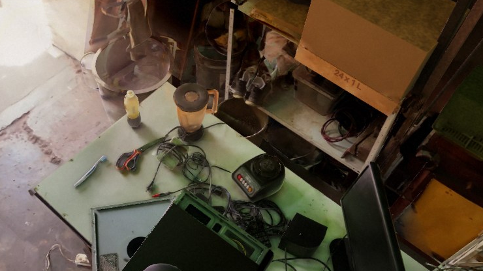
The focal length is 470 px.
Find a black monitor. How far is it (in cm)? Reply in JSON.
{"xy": [371, 265], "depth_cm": 151.3}
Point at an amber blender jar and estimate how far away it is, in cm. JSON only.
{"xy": [191, 127], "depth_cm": 194.5}
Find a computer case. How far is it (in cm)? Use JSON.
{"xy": [233, 233], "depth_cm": 158.1}
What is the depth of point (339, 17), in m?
1.851
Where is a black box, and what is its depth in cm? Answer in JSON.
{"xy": [301, 225], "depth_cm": 170.7}
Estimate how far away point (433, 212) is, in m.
2.279
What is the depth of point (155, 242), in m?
1.509
